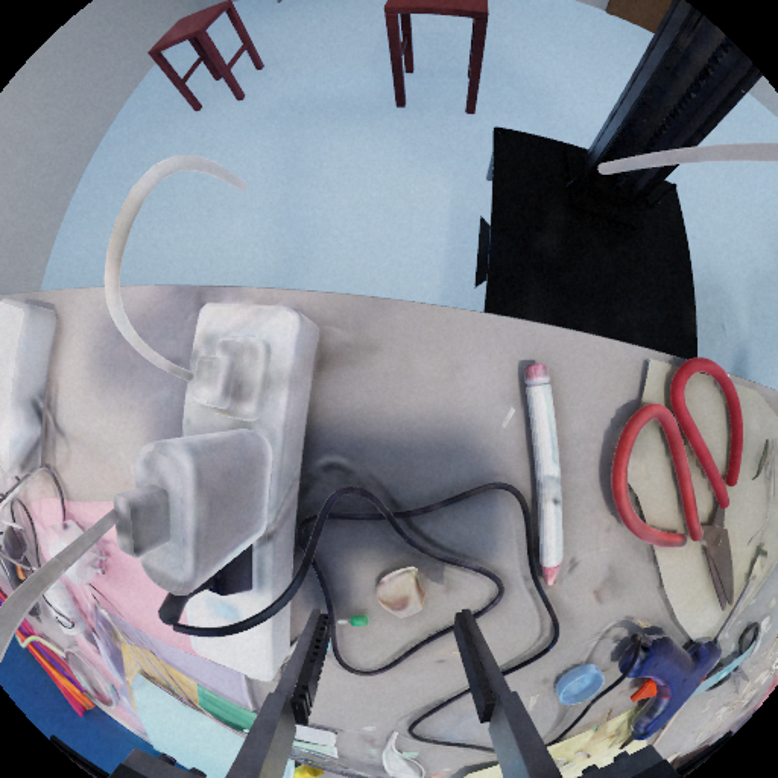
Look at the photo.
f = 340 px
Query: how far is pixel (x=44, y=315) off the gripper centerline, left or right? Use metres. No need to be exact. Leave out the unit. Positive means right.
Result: -0.29
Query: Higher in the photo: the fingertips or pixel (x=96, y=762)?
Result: the fingertips
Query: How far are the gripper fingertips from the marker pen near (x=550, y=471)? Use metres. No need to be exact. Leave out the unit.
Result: 0.10
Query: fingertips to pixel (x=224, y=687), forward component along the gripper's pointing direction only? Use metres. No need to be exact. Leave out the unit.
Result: 0.05
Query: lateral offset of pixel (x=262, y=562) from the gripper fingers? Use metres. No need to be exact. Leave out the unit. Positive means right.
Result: -0.06
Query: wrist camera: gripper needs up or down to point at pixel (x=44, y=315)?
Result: up
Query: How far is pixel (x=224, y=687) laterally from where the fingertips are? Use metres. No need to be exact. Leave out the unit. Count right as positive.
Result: -0.12
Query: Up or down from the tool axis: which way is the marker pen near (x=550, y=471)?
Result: up
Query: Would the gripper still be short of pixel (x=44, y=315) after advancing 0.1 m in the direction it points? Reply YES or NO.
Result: NO
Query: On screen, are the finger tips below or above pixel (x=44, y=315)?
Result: below
